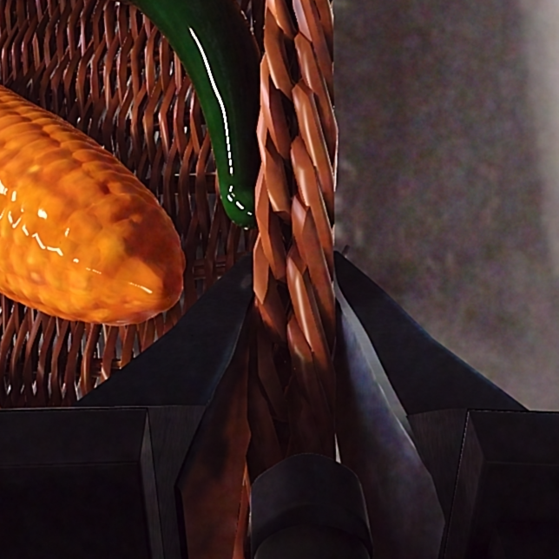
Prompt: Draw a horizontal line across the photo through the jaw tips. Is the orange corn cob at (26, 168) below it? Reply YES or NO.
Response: NO

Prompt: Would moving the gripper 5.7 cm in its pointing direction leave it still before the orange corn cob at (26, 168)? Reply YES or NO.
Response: NO

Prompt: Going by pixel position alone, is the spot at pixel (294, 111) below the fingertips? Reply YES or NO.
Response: NO

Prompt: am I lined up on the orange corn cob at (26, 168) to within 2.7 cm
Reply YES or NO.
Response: NO

